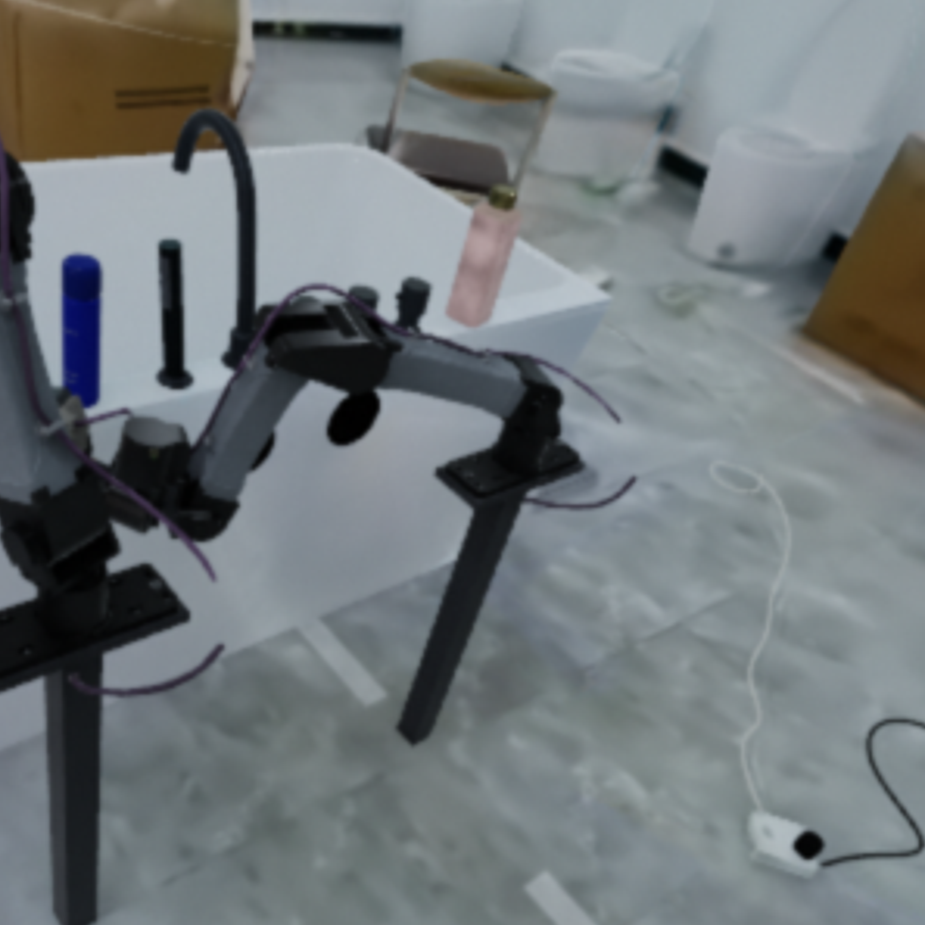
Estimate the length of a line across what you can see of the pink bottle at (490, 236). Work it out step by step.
Physical size ~ 21.5 cm
Edges: (463, 323), (507, 184)
Apparent size = sqrt((507 - 463)**2 + (323 - 184)**2) = 146 px
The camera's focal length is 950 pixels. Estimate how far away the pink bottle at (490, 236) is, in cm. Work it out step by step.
Depth = focal length * physical size / apparent size = 950 * 21.5 / 146 = 139.9 cm
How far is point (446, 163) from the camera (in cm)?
256.0
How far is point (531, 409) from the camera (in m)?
1.136
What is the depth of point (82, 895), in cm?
120.4
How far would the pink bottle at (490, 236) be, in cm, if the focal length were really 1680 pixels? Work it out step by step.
Depth = focal length * physical size / apparent size = 1680 * 21.5 / 146 = 247.4 cm
